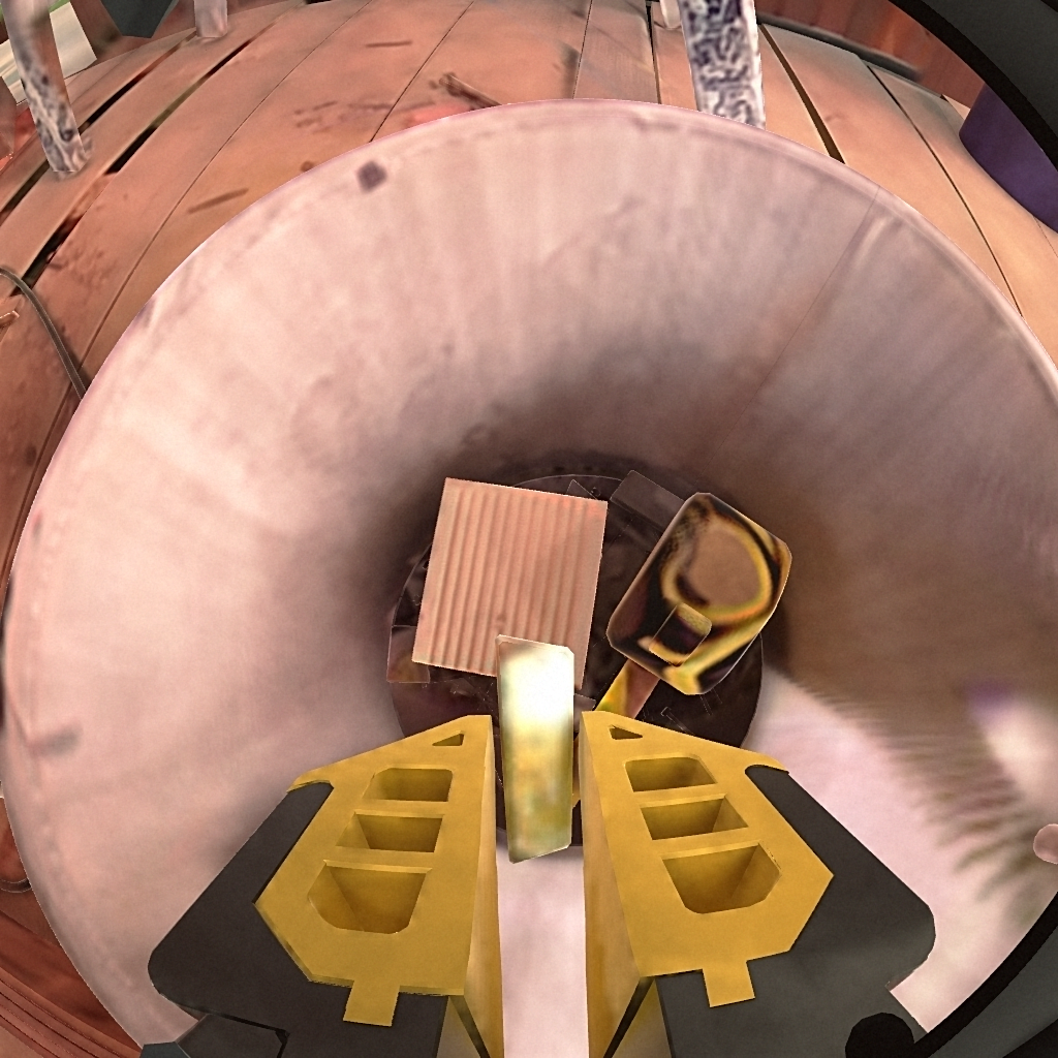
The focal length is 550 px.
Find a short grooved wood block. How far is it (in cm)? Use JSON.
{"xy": [474, 564], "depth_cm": 21.8}
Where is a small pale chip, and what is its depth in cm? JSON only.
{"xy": [531, 751], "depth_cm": 8.9}
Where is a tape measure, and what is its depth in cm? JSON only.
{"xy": [667, 611], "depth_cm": 20.3}
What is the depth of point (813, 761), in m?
0.186
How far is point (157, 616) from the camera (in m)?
0.120
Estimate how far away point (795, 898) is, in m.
0.037
